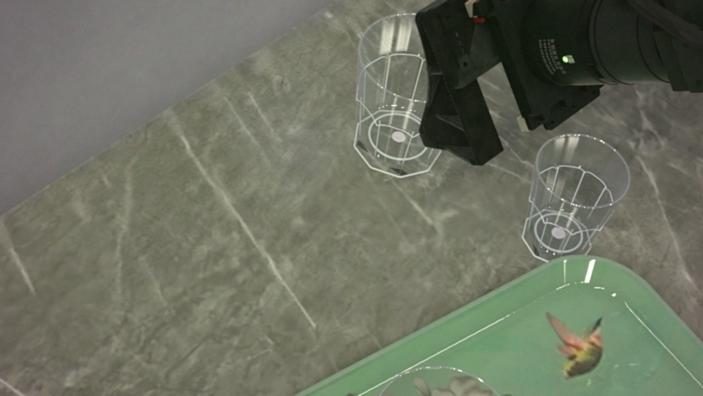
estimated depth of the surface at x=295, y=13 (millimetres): 1197
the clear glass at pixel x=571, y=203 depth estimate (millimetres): 1040
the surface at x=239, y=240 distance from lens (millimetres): 1077
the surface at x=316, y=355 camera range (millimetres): 1028
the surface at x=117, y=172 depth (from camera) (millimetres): 1097
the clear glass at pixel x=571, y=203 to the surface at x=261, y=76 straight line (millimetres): 263
